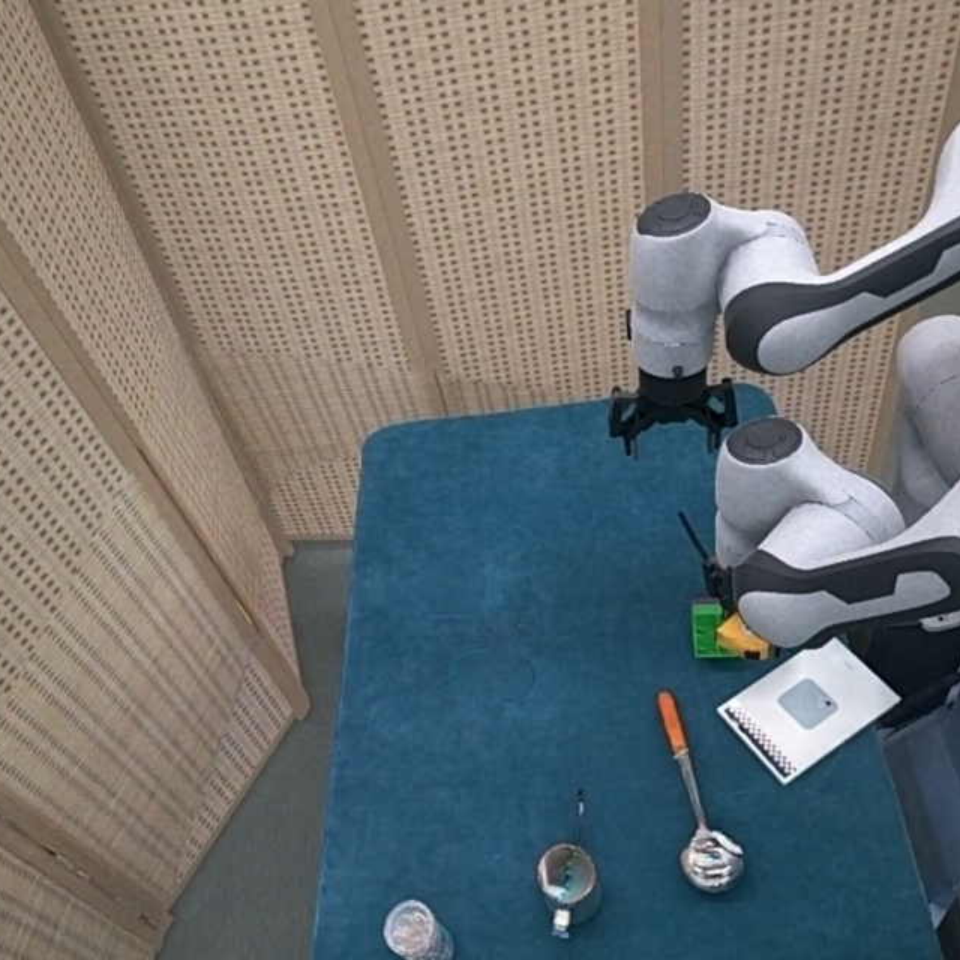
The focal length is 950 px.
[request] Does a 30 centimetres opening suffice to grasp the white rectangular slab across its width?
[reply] yes
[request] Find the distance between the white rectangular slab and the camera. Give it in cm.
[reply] 123.6 centimetres
